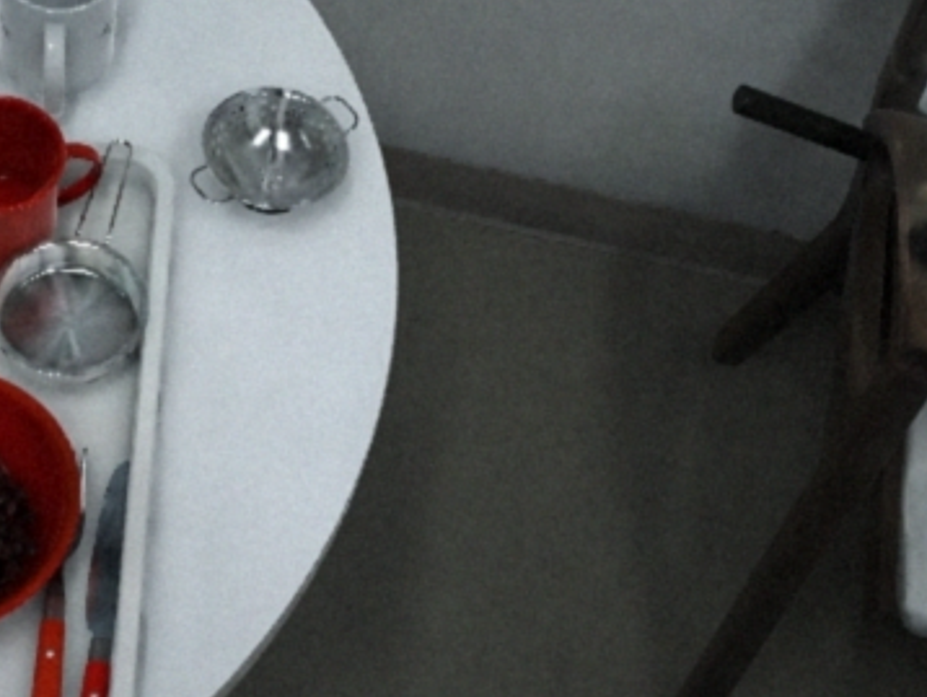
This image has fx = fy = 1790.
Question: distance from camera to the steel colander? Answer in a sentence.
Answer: The distance between the camera and the steel colander comes out to 123.5 centimeters.

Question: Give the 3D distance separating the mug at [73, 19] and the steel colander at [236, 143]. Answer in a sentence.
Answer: The actual distance between the mug at [73, 19] and the steel colander at [236, 143] is close to 14.3 centimeters.

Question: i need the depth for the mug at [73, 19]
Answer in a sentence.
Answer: The distance from the camera to the mug at [73, 19] is 118.6 centimeters.

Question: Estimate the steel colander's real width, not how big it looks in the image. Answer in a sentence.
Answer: Width-wise, the steel colander comes in at 10.0 centimeters.

